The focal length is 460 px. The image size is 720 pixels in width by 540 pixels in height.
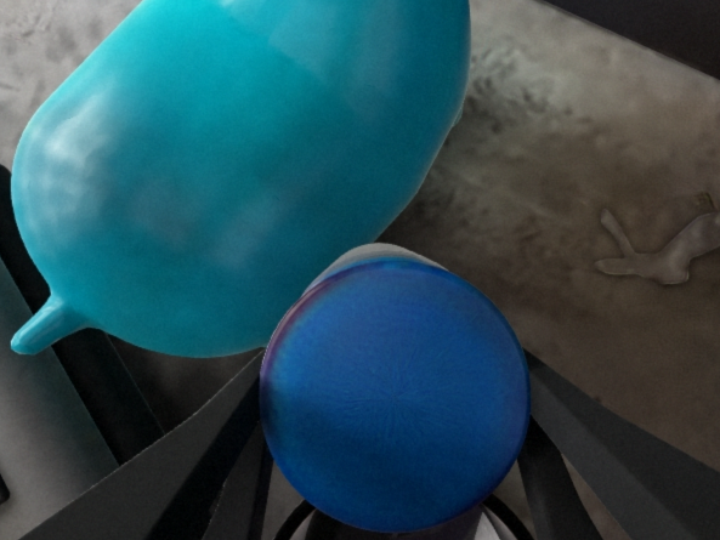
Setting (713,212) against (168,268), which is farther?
(713,212)

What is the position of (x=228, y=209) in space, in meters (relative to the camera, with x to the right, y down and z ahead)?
(-0.080, -0.037, 0.276)

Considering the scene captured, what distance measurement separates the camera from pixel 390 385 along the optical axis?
9.9 centimetres

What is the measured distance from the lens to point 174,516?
0.206ft

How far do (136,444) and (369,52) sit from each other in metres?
0.411

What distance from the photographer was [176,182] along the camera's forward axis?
0.879 ft

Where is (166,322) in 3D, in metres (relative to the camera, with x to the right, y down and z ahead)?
(-0.122, 0.032, 0.293)

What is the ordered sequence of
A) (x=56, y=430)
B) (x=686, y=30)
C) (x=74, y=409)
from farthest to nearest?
(x=686, y=30) → (x=74, y=409) → (x=56, y=430)

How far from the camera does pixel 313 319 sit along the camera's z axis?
0.321 feet

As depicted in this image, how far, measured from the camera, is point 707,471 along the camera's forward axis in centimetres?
6.5

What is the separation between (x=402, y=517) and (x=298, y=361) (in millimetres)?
40

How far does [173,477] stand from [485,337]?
63mm

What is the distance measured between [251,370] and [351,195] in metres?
0.226

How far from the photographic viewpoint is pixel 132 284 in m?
0.277

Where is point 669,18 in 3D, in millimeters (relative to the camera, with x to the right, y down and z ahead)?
(348, -283, 497)

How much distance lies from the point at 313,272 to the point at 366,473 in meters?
0.229

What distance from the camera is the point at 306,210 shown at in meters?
0.299

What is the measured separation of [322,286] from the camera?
0.320 feet

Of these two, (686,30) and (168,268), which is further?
(686,30)

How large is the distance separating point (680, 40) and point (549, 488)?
0.616 metres

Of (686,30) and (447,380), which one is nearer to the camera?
(447,380)

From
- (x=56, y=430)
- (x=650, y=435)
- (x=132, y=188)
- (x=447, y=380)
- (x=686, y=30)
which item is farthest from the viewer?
(x=686, y=30)

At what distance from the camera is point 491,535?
45.5cm
